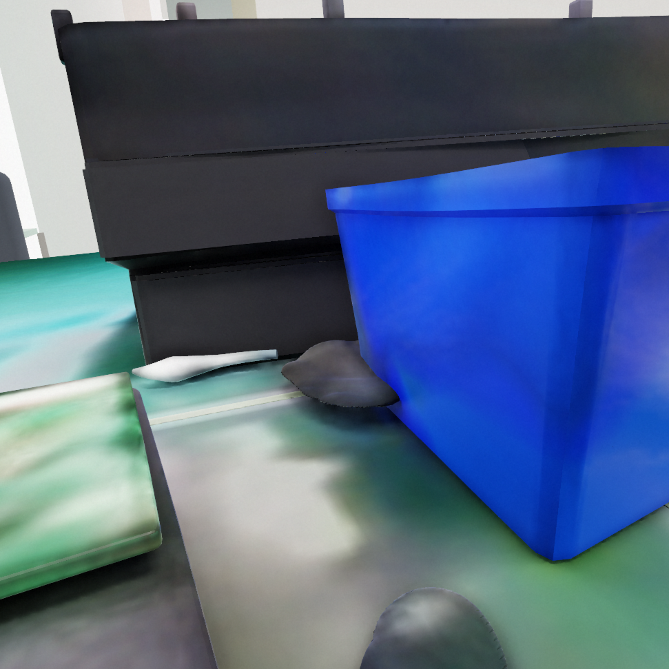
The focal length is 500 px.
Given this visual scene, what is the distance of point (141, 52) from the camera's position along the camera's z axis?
15.5cm

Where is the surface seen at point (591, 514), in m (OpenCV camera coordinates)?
(0.044, 0.031, 0.086)

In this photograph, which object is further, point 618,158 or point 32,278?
point 32,278

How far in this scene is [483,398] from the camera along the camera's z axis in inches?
3.73

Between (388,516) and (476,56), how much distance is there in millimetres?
161

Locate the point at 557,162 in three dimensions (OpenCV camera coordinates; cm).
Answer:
(2.7, -2.1, 6.0)

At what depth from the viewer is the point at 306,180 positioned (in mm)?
176

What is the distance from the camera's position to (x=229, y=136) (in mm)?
168

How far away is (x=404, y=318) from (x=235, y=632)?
75 mm

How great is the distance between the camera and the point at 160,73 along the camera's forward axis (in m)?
0.158

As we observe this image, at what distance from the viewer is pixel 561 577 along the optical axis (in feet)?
0.280

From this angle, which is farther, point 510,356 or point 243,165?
point 243,165

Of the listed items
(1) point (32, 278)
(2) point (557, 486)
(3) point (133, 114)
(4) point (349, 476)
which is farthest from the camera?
(1) point (32, 278)

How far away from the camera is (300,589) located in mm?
87

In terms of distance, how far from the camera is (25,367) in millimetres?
218

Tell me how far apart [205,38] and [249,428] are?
0.124 meters

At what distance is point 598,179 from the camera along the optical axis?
57 millimetres

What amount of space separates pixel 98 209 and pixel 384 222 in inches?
4.02

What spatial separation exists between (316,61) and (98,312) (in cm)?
22.2

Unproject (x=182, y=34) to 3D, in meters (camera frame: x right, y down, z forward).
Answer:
(-0.048, -0.095, 0.156)

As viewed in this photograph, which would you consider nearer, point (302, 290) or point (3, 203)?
point (302, 290)

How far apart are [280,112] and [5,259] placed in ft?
3.781

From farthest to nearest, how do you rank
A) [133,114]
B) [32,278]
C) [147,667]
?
[32,278], [133,114], [147,667]
